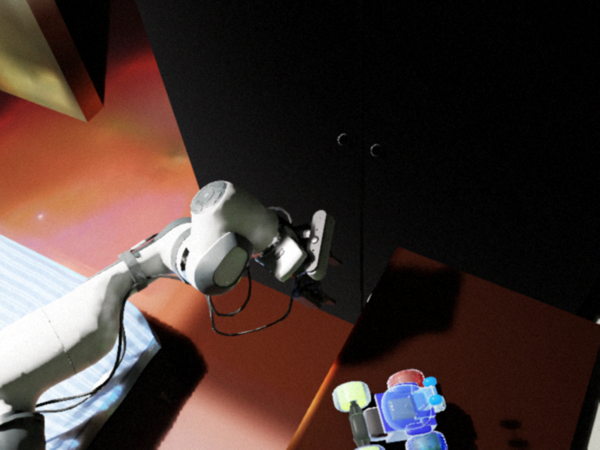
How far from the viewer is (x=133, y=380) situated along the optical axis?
1.68 metres

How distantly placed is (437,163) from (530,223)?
0.759 ft

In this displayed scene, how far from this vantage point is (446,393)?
1069 mm

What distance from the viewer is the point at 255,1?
115.0cm

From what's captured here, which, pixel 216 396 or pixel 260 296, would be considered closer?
pixel 216 396

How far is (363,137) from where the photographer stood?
4.309ft

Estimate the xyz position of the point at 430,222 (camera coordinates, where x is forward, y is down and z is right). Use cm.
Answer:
(139.6, -0.7, 31.0)

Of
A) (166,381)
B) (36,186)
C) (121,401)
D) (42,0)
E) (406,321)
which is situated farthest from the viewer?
(36,186)

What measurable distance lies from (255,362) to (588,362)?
1174mm

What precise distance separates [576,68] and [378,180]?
0.53 m

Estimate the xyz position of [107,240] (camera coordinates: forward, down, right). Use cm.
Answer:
(238.6, 6.2, -78.4)

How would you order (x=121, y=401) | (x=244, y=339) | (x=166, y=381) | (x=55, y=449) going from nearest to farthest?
1. (x=55, y=449)
2. (x=121, y=401)
3. (x=166, y=381)
4. (x=244, y=339)

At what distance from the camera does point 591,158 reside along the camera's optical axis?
40.81 inches

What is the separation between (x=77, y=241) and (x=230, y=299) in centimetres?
71.9

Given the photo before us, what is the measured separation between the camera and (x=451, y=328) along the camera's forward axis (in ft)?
3.76

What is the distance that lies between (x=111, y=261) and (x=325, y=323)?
2.941ft

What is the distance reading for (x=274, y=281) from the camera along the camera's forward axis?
208.7 centimetres

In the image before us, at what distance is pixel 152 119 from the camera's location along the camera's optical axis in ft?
9.21

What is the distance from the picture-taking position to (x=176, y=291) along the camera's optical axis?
2211 mm

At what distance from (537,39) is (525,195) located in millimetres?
358

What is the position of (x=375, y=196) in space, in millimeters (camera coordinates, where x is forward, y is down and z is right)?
(1427, -69, 184)

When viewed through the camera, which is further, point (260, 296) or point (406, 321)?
point (260, 296)

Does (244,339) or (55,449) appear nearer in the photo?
(55,449)
